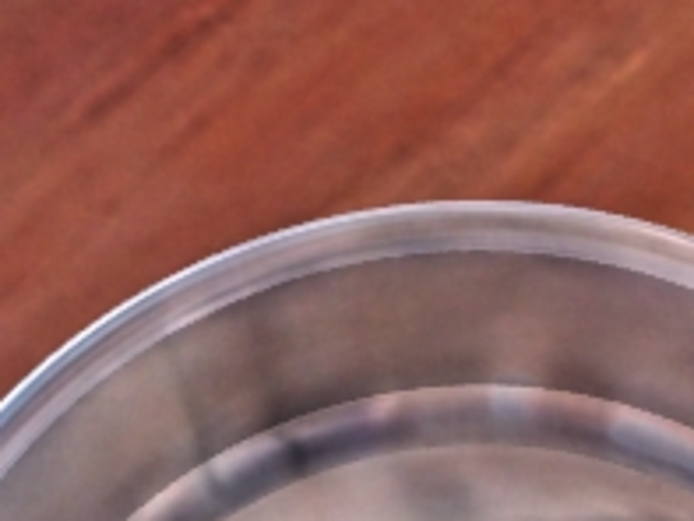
How far does the camera sit from the spot at pixel (639, 117)? Measure in centimeters. A rough figure will do. Don't use digits.
twenty-six centimetres
how far is it the spot at pixel (86, 410) to the spot at pixel (639, 117)
Measure in centimeters. A rough figure will do. Don't use digits.
seven centimetres
Give me the range from the camera to the spot at pixel (551, 1). Measure in centimeters. A rough figure will do. Don't use digits.
twenty-six centimetres
Tell me the distance between the spot at pixel (487, 498) and the spot at pixel (68, 248). Measure in centimeters. A rough figure will do. Don't use digits.
five centimetres
Report the depth value at the spot at pixel (8, 205). Measure in centimeters. A rough figure will do. Don't use digits.
twenty-six centimetres
Camera-wise, the spot at pixel (68, 248) or the spot at pixel (86, 410), which is closer?
the spot at pixel (86, 410)
Work out how far the spot at pixel (428, 403) is from the camera's viewpoint. Measure in centimeters. A rough figure will do. Don't use digits.
twenty-four centimetres
